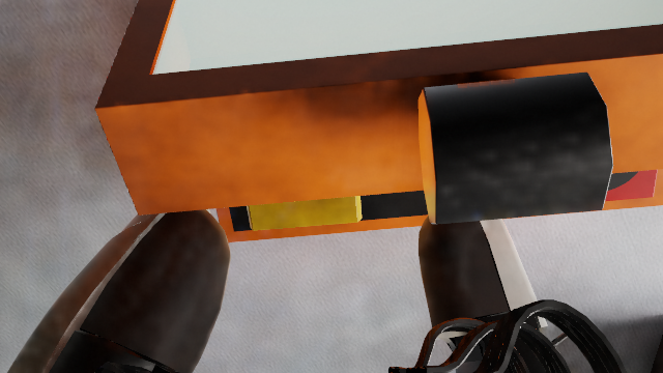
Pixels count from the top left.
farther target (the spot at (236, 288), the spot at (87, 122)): spot at (236, 288)
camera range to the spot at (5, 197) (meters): 0.229
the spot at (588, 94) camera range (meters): 0.093
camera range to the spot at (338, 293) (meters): 0.250
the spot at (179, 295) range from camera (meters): 0.133
